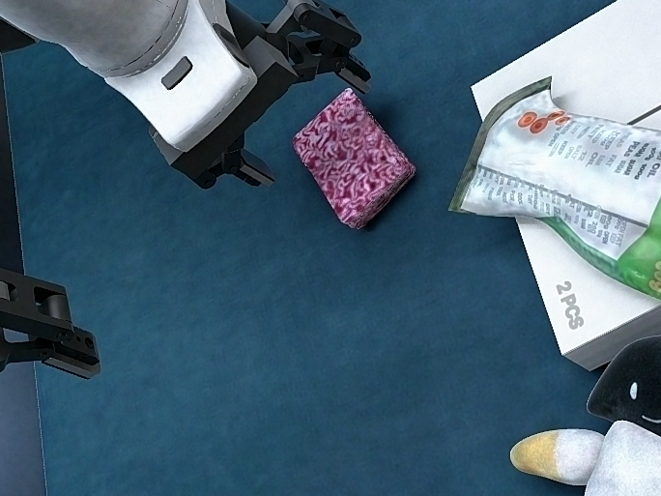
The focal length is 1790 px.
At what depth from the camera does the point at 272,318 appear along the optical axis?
4.102 ft

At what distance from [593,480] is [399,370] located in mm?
187

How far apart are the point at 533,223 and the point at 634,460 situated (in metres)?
0.171

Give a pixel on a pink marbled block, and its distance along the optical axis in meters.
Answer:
[357,147], 1.234 meters

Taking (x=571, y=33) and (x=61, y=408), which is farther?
(x=61, y=408)

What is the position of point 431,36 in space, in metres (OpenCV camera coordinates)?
(0.070, -0.147, 1.250)

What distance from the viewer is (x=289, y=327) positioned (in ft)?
4.066

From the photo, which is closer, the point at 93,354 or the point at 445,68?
the point at 93,354

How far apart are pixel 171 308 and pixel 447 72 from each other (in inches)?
10.51

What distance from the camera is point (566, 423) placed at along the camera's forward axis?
3.598ft

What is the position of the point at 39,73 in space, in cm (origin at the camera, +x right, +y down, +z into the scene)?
(-24.0, -14.3, 146.7)

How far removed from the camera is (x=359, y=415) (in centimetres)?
118.3

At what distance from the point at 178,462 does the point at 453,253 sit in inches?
9.86

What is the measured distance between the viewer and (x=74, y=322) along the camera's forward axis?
1.356m

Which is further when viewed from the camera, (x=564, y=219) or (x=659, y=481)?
(x=564, y=219)

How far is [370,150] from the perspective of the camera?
122.7cm

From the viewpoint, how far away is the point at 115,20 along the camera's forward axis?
101.7cm

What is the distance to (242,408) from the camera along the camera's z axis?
124.0 centimetres
